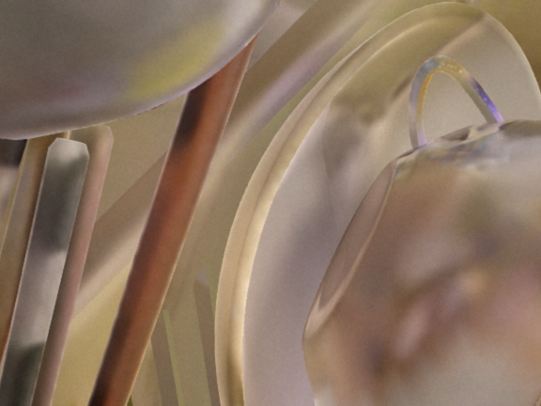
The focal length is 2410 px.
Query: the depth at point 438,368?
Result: About 58.8 cm from the camera.
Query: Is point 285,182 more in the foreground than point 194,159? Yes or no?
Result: no
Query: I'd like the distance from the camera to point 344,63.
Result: Roughly 61.0 cm.
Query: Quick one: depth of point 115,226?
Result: 59.8 cm, roughly.
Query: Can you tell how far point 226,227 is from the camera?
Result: Estimated at 62.9 cm.
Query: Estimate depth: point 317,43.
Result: I'd estimate 63.9 cm.
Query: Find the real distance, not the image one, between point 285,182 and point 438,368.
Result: 7.5 cm or so.
